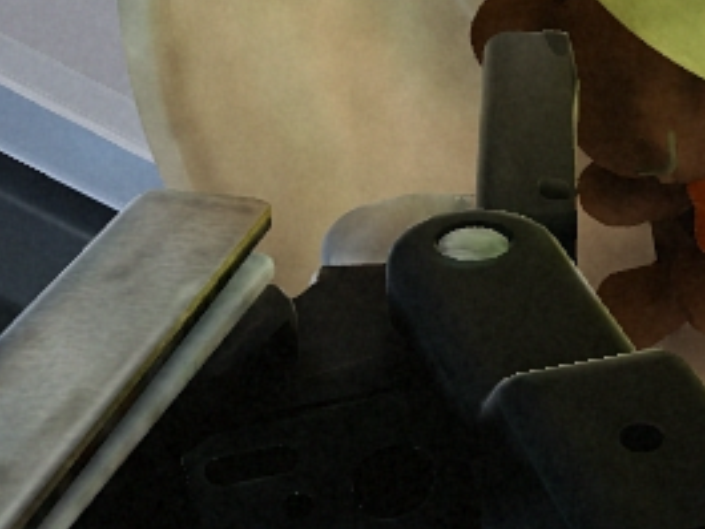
does the point at (x=581, y=400) exceed 50 millimetres in distance from the camera

Yes

what is distance of the point at (x=373, y=447) to the camera
Give it in mm.

123

How far back is the point at (x=33, y=174) relative to the point at (x=570, y=381), as seen by the camera (mm)?

226

distance camera the point at (x=333, y=525)
Give it in mm.

125

So how far away from us is the point at (x=685, y=166) in this picture (mm)?

186

Find the depth of the point at (x=309, y=264). Give it in mm.

186

